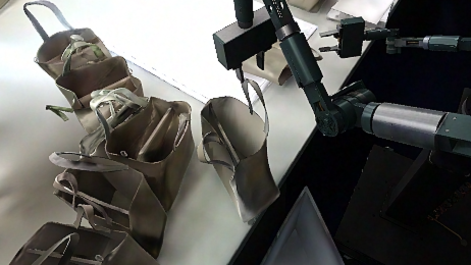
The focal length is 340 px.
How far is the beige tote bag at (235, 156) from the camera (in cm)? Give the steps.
Actual size ≈ 39.5 cm
Endpoints: (226, 96), (246, 222)
Size in the image = √((246 − 226)² + (222 − 96)²) = 128 px
Depth = focal length × actual size / size in the image = 340 × 39.5 / 128 = 104.9 cm
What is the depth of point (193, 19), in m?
1.606
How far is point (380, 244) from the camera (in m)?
1.479
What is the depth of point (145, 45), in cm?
152.0
